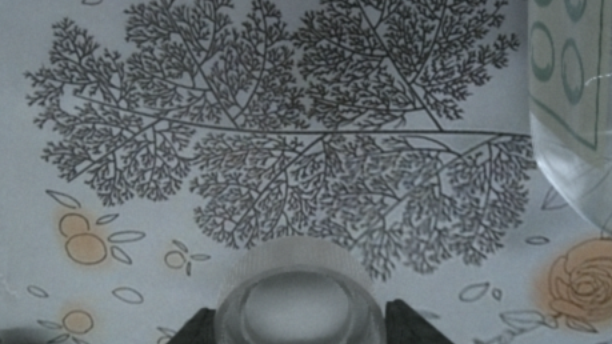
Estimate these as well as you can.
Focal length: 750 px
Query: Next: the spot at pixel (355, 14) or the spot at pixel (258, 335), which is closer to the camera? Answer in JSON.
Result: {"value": "spot at pixel (258, 335)"}
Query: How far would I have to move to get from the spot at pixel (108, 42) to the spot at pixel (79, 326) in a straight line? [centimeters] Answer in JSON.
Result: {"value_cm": 8.4}
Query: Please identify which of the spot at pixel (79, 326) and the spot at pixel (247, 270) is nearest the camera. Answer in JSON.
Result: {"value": "spot at pixel (247, 270)"}
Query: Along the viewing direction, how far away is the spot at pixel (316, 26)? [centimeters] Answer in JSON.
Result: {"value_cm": 18.6}
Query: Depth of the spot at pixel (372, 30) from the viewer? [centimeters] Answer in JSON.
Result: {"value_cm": 18.7}
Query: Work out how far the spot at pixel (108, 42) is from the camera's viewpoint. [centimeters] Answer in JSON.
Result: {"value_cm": 18.6}
